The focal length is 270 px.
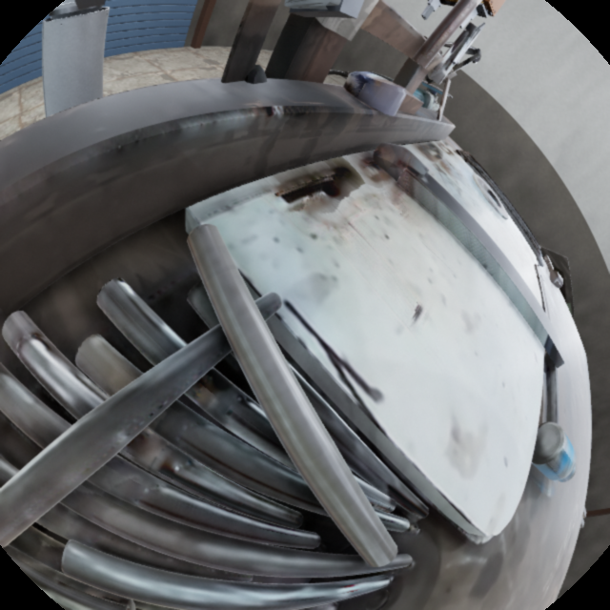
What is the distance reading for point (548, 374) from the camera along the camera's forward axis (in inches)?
10.06

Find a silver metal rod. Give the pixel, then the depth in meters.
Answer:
(225,301), 0.075 meters

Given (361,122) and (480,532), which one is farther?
(361,122)

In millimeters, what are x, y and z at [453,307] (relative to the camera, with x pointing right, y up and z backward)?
(100, -2, -162)

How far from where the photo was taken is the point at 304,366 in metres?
0.114

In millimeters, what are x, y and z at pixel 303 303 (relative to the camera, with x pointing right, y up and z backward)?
(-1, 1, -111)

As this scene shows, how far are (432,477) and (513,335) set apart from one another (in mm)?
175

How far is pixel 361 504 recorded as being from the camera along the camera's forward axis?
0.073 meters

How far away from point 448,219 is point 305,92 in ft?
0.513

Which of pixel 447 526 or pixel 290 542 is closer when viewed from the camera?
pixel 290 542

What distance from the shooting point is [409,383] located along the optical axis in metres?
0.119

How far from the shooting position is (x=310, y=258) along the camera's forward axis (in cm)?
12.3

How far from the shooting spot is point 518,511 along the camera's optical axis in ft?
0.463

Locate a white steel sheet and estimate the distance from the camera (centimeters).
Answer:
[379, 317], 12.7 centimeters

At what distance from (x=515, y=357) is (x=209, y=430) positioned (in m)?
0.244

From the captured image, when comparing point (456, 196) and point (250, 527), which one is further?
point (456, 196)

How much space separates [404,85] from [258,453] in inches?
16.82

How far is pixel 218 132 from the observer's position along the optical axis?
0.097 m

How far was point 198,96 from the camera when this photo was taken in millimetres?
91
